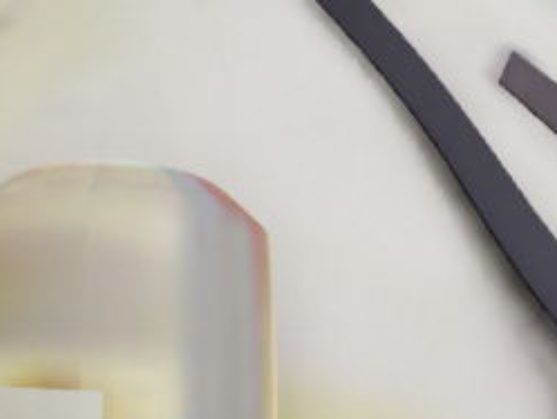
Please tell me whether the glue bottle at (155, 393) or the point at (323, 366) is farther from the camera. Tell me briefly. The point at (323, 366) is the more distant one.
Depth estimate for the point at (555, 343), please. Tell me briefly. Estimated at 5.9 in.
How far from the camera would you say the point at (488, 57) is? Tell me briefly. The camera is 7.2 in from the point at (488, 57).
